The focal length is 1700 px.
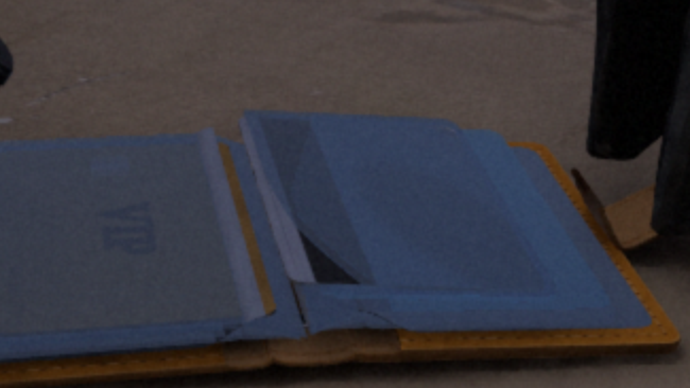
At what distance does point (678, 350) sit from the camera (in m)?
0.355

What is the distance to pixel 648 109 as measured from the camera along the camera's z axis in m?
0.414

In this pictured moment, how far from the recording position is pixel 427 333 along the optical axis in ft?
1.132

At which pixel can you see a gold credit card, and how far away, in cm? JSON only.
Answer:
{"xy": [245, 213], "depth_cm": 38.0}

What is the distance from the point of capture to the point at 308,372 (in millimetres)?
341

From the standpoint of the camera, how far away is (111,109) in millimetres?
457

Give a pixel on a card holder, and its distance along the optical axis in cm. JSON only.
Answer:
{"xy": [446, 270], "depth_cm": 35.1}

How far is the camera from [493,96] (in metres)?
0.482

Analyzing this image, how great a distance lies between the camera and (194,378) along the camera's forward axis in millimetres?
336

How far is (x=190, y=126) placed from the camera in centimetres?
45.0
